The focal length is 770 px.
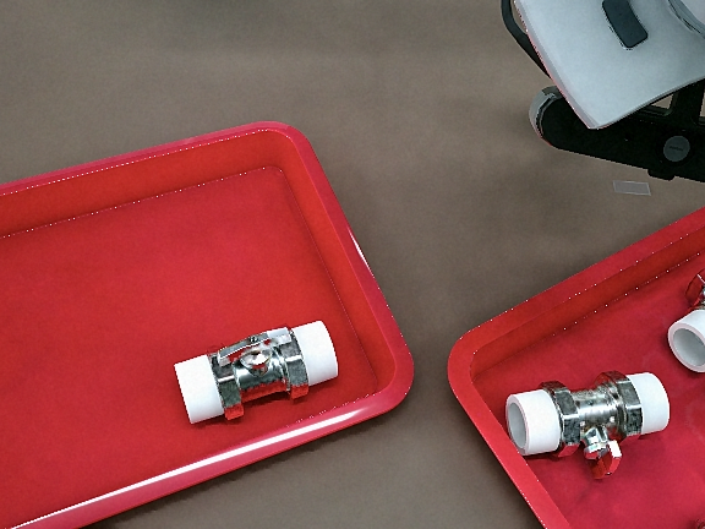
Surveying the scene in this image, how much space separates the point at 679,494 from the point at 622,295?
0.512ft

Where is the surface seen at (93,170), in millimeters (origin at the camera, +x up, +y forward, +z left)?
(71, 587, 196)

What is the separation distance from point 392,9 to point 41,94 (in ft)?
1.115

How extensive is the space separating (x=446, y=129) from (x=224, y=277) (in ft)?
0.802

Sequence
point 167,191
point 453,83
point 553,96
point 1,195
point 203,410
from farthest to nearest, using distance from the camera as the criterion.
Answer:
point 453,83, point 167,191, point 1,195, point 203,410, point 553,96

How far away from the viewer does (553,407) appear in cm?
49.8

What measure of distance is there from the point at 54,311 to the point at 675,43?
45.2cm

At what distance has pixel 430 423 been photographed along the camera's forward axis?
1.763ft

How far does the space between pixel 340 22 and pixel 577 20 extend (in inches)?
19.40

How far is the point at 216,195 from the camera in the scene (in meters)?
0.625

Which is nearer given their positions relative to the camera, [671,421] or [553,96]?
[553,96]

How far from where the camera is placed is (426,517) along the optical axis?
0.503 m

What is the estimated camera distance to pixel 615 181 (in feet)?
2.186

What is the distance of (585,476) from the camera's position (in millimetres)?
521

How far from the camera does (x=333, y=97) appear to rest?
2.279 ft

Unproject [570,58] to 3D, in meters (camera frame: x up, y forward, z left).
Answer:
(0.079, 0.291, -0.084)

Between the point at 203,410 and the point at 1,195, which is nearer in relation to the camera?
the point at 203,410

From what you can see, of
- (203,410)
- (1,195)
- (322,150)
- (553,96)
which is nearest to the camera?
(553,96)

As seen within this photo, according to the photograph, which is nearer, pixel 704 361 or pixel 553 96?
pixel 553 96

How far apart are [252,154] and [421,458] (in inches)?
10.98

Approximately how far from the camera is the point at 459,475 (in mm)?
519

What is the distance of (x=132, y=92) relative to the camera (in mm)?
680

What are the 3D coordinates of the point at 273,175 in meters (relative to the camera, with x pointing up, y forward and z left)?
(0.074, 0.640, 0.066)
